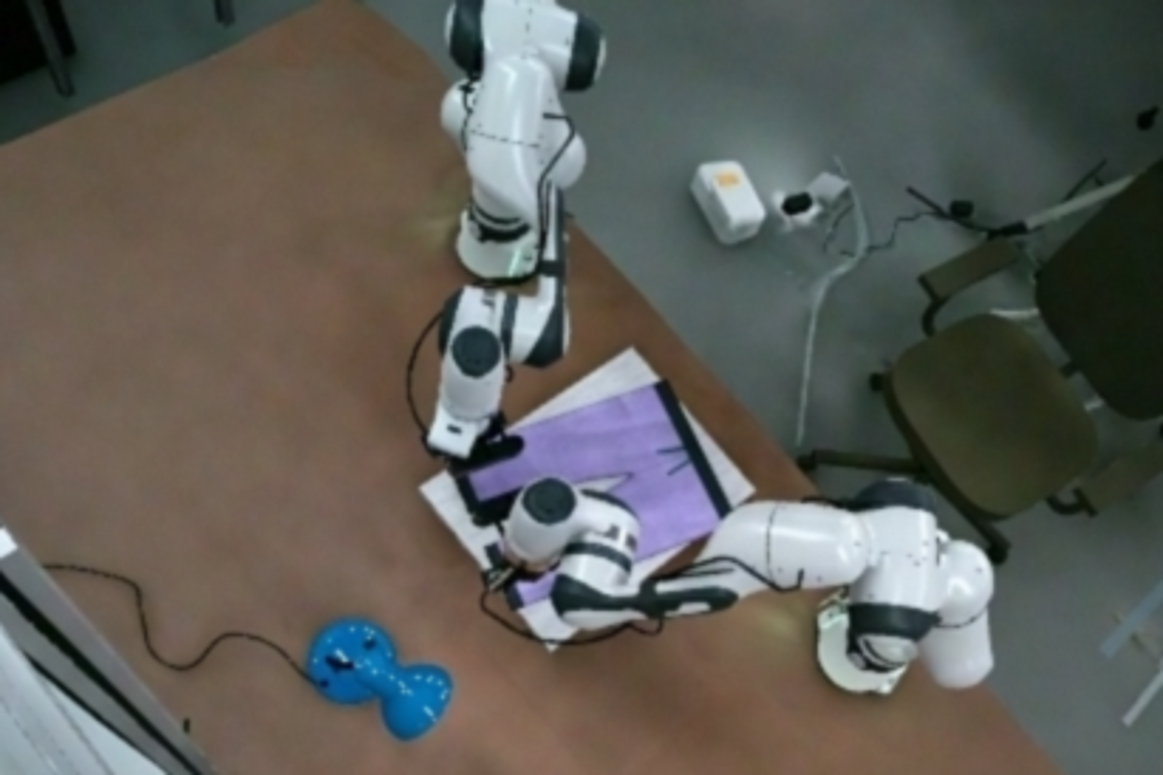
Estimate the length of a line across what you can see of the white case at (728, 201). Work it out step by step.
Real size: about 24.2 cm
Edge pixels: (710, 164), (746, 236)
Apparent size = sqrt((746 - 710)^2 + (236 - 164)^2) = 80 px
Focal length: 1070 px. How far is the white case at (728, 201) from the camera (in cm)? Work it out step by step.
Distance from the camera = focal length * real size / apparent size = 1070 * 24.2 / 80 = 323.7 cm
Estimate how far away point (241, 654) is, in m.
1.75
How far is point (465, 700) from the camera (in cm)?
180.6
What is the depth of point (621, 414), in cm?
195.9
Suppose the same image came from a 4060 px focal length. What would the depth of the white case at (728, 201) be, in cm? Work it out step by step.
Distance from the camera = focal length * real size / apparent size = 4060 * 24.2 / 80 = 1228.2 cm
